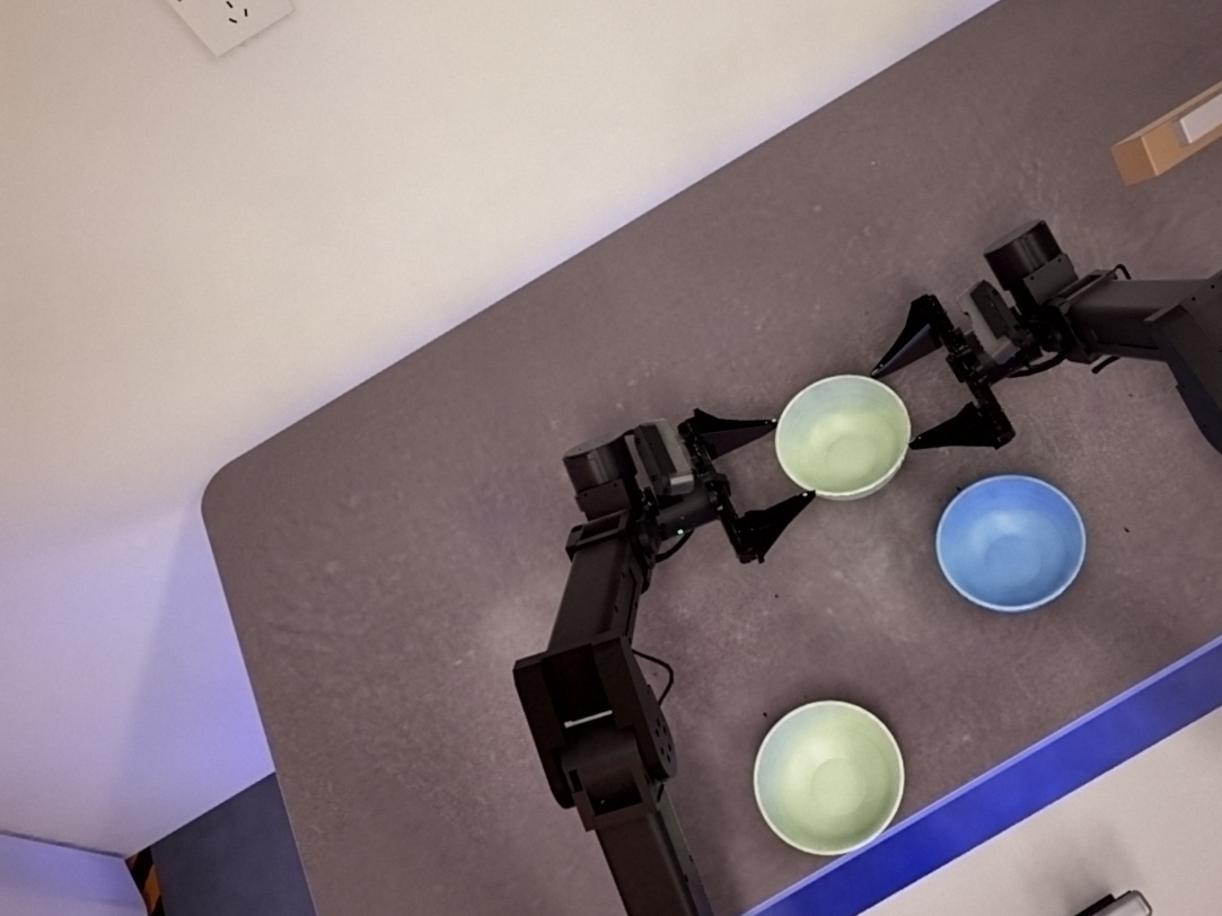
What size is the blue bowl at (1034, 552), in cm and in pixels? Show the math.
Actual size ≈ 13.5 cm
Edges: (935, 543), (1085, 543)
Apparent size = 1085 - 935 = 150 px
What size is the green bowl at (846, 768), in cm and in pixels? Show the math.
Actual size ≈ 13.4 cm
Edges: (775, 831), (882, 724)
Apparent size = √((882 - 775)² + (831 - 724)²) = 151 px
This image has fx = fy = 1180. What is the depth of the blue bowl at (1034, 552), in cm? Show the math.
Distance = focal length · actual size / apparent size = 1180 · 13.5 / 150 = 106.2 cm
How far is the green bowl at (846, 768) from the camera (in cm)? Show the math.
Distance = focal length · actual size / apparent size = 1180 · 13.4 / 151 = 104.7 cm
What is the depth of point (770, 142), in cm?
144.8
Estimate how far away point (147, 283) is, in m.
1.215
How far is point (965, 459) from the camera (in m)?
1.202
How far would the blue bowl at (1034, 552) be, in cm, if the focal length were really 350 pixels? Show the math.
Distance = focal length · actual size / apparent size = 350 · 13.5 / 150 = 31.5 cm
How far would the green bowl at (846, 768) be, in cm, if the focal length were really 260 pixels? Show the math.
Distance = focal length · actual size / apparent size = 260 · 13.4 / 151 = 23.1 cm
